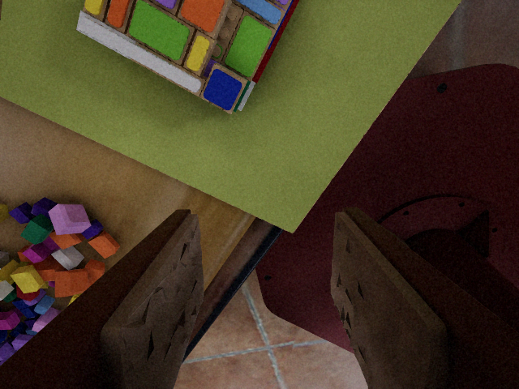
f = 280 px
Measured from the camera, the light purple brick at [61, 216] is 6.6 inches away.
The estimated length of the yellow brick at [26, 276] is 0.8 inches.
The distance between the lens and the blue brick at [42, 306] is 8.4 inches.
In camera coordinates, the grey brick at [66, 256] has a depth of 7.6 inches.
